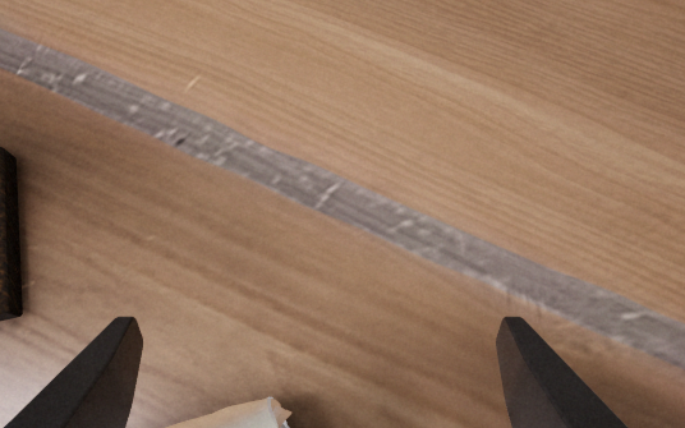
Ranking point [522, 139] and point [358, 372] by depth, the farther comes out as point [522, 139].
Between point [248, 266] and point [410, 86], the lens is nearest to point [248, 266].
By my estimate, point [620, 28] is 30.6 cm from the camera.
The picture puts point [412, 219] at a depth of 26.1 cm.
